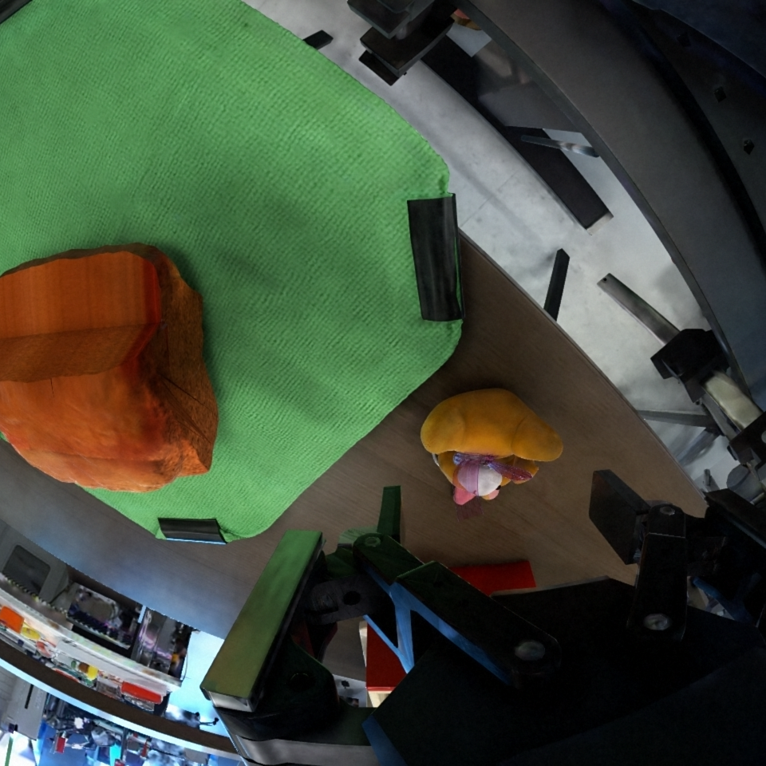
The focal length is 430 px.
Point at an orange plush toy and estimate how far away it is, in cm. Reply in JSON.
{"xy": [489, 445], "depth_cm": 17.7}
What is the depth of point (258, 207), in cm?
13.9
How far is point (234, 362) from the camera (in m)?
0.18
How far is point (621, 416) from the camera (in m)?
0.21
